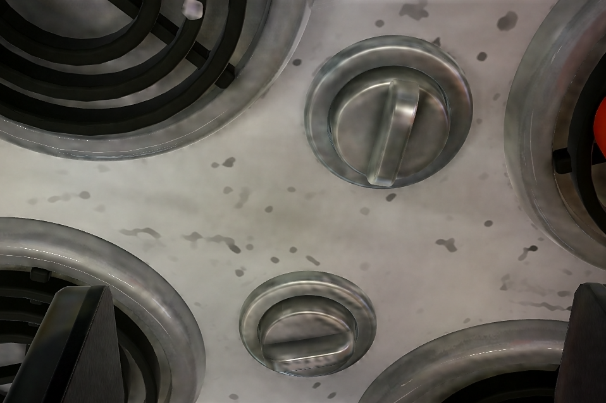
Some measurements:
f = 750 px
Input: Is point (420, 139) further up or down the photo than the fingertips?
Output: Up
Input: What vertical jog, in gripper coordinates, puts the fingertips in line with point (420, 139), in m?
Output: down by 0.025
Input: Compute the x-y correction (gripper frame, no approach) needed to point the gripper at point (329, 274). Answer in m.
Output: right by 0.010 / down by 0.087
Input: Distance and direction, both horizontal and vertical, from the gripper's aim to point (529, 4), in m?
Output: right by 0.064 / up by 0.015
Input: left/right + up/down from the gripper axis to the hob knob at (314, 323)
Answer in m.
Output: right by 0.004 / down by 0.103
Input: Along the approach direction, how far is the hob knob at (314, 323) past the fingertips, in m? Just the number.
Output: 0.146
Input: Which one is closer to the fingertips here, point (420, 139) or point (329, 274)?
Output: point (420, 139)
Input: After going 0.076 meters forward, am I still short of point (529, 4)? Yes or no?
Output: Yes
